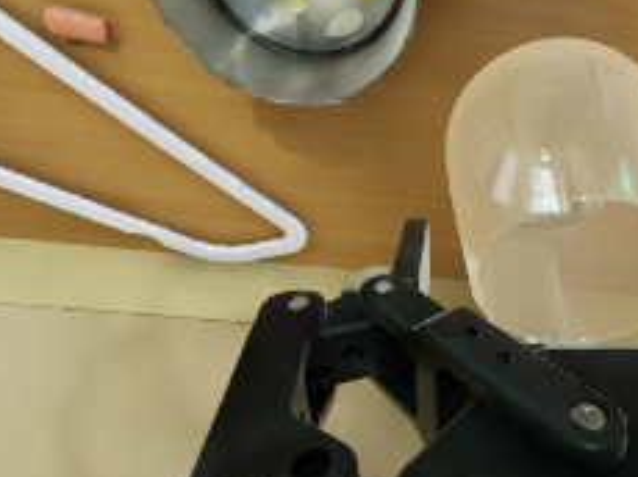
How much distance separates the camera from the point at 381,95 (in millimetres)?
232

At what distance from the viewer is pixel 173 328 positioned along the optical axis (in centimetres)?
31.0

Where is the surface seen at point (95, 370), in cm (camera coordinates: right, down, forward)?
(-10.0, 6.5, 29.9)

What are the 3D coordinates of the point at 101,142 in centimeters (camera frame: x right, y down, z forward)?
(-9.6, -4.8, 29.4)

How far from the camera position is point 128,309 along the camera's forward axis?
1.046 feet

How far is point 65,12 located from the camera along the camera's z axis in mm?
241

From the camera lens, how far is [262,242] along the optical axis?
317mm

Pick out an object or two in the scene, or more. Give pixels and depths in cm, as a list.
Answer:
- white hanger [178,148]: 27.4 cm
- pinkish-orange chunk [67,23]: 24.1 cm
- clear stemless glass [528,140]: 13.6 cm

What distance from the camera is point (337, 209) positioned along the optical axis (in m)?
0.289

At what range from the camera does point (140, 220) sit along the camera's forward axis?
322mm

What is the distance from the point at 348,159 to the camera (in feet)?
0.863
